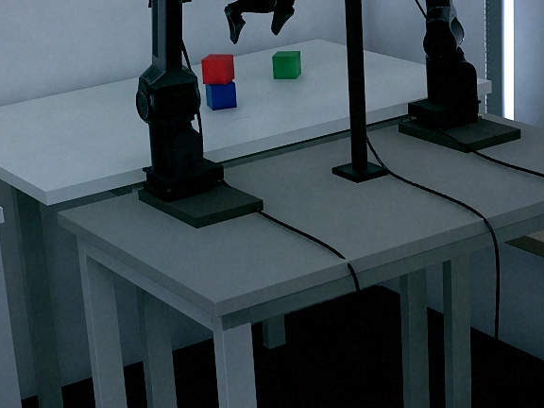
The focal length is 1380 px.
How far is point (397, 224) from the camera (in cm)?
216.8
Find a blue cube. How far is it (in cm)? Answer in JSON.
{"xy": [225, 93], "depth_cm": 273.8}
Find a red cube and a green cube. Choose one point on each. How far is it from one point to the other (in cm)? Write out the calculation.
Red cube: pixel (220, 72), depth: about 272.7 cm
Green cube: pixel (287, 63), depth: about 293.0 cm
Offset in the image plane: about 14.9 cm
Depth offset = 293.0 - 272.7 = 20.3 cm
Distance = sqrt(offset in the image plane^2 + depth offset^2) = sqrt(14.9^2 + 20.3^2) = 25.2 cm
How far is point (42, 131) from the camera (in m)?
2.692
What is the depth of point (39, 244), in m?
2.989
